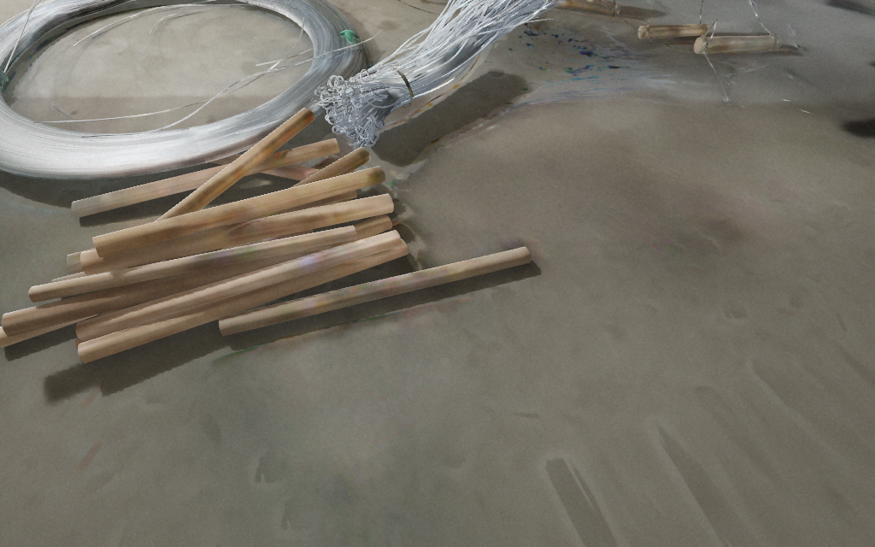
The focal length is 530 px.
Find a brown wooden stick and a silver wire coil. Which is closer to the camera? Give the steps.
Brown wooden stick: pixel (280, 310), depth: about 37.3 cm
Silver wire coil: pixel (337, 34), depth: about 60.3 cm
Comparison: 37.3 < 60.3
Closer to the camera: brown wooden stick
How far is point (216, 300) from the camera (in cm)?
36.9
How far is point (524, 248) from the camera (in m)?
0.42
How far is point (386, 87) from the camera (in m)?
0.49
